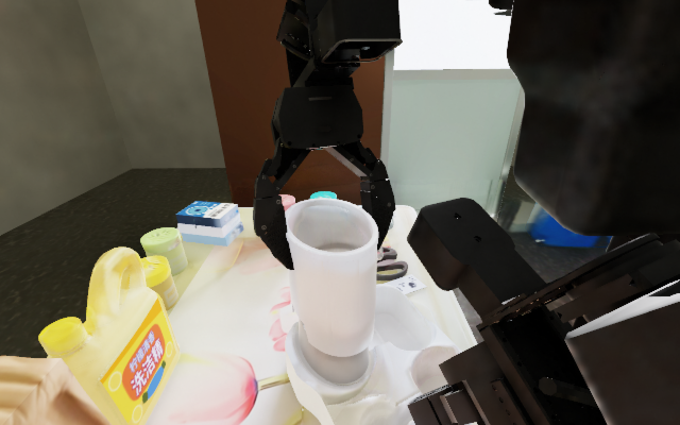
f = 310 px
Estimate the camera's range to the white container. Round it. Answer in a sentence.
The range from the camera to the white container is 40 cm.
How long would the white container be if I held it up to a ruler? Round it. Answer in a sentence.
The span of the white container along its longest direction is 17 cm.
